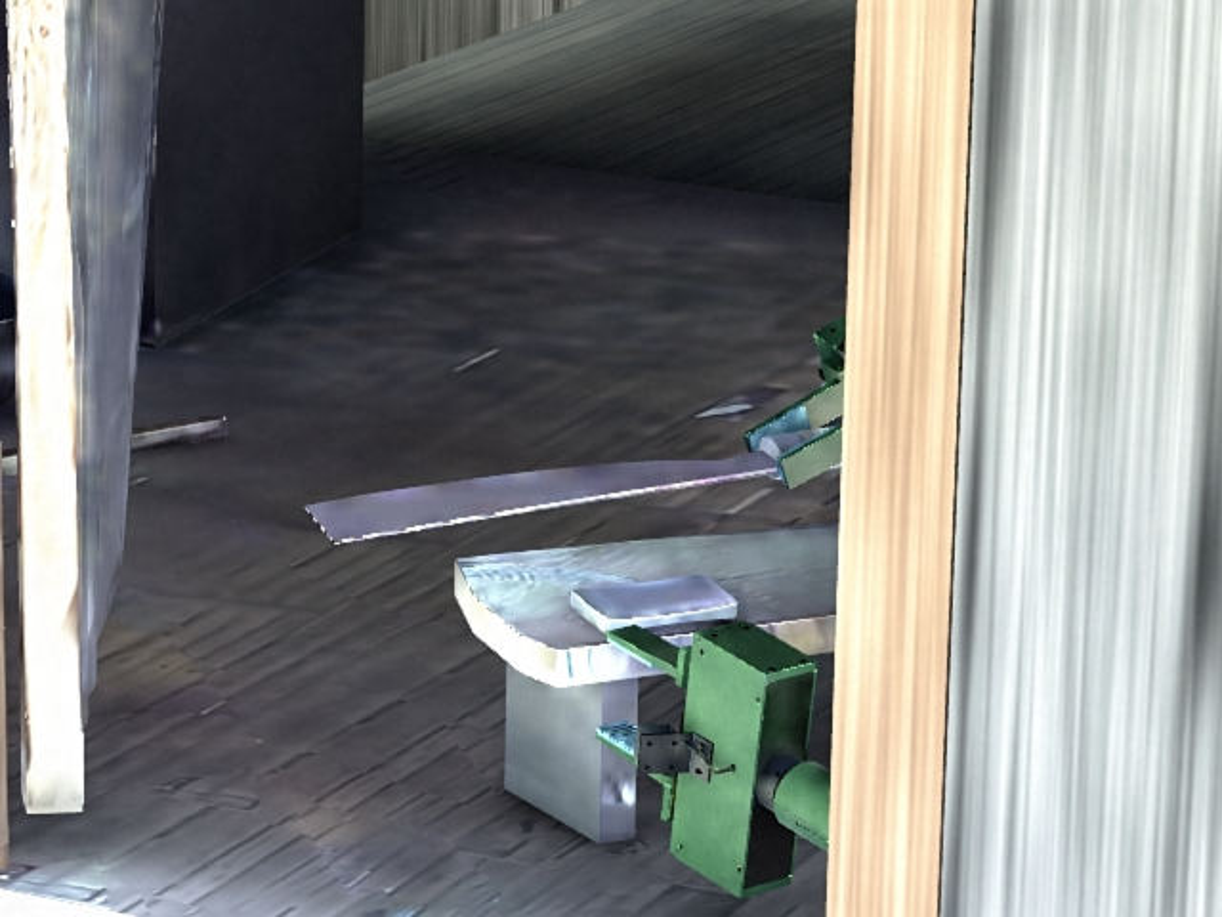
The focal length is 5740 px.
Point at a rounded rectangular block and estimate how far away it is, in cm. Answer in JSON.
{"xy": [604, 602], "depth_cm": 371.6}
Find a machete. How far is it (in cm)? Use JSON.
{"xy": [575, 486], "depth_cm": 380.2}
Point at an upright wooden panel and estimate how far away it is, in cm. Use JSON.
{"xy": [79, 341], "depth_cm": 360.1}
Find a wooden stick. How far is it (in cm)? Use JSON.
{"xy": [144, 442], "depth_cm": 459.8}
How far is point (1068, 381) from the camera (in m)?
3.20
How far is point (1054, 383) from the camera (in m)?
3.20
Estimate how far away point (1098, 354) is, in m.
3.19
